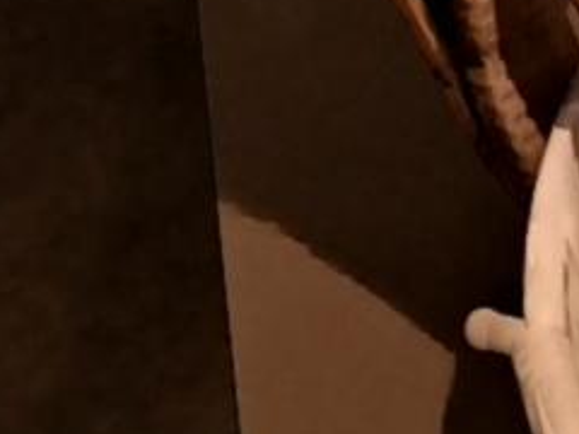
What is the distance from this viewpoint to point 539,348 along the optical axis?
13.20 inches

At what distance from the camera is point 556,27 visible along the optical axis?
0.382m

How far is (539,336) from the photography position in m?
0.337

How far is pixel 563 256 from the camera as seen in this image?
35.6 cm
